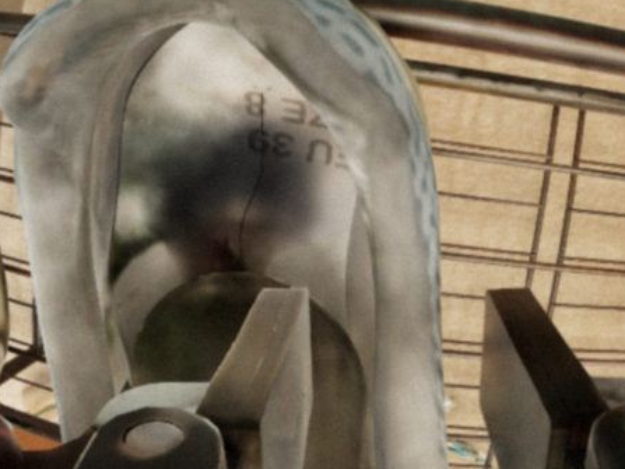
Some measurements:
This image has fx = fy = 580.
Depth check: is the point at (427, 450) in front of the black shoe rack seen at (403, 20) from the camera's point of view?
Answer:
Yes.
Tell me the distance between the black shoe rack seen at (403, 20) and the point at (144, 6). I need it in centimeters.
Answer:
approx 10.3 centimeters
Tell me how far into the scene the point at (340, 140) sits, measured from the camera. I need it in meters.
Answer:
Depth: 0.069 meters.
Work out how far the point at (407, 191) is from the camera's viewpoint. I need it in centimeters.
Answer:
The point at (407, 191) sits about 7.5 centimeters away.
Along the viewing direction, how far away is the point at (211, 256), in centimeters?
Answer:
Around 14.0 centimeters.
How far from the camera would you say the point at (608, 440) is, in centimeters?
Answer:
Around 4.2 centimeters.
